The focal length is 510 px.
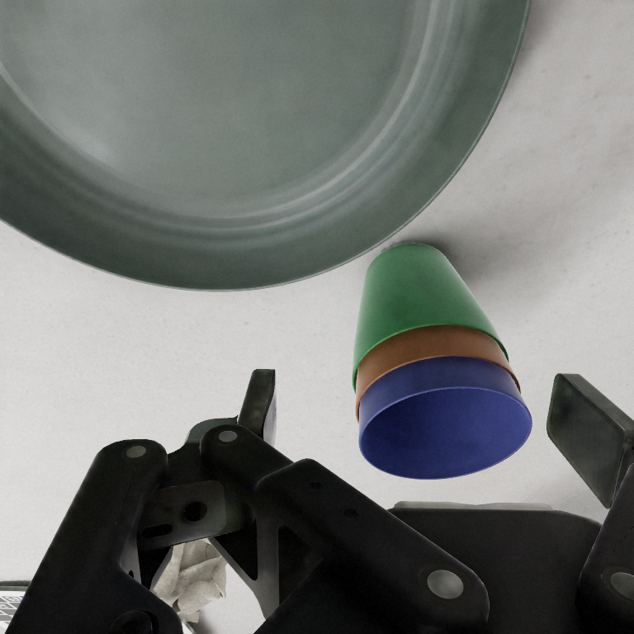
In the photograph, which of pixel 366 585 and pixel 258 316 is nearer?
pixel 366 585

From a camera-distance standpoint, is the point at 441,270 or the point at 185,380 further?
the point at 185,380

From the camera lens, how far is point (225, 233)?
0.896 ft

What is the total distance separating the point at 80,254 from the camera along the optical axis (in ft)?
0.833

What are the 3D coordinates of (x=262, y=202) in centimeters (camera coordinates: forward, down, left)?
(26.6, -5.9, 2.8)

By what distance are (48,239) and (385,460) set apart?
19.7 cm

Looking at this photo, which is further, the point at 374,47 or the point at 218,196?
the point at 218,196

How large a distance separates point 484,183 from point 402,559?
0.234m

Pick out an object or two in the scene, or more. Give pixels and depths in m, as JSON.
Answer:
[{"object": "blue cup", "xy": [484, 414], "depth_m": 0.262}, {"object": "orange cup", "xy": [370, 366], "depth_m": 0.235}, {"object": "green cup", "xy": [396, 283], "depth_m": 0.260}]

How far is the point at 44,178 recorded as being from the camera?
0.808ft

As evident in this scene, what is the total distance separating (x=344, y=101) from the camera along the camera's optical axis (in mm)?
230

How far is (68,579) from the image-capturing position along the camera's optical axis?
75mm

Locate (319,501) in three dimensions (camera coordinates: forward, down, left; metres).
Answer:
(0.085, 0.031, 0.000)

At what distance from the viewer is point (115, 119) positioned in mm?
234

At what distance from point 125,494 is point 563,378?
0.404 feet

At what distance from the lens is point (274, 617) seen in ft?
0.240

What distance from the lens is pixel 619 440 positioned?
0.123 m

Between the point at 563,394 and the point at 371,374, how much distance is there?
0.305 ft
